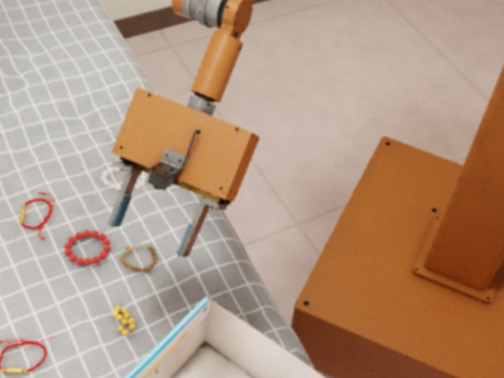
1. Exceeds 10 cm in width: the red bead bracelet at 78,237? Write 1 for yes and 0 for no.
0
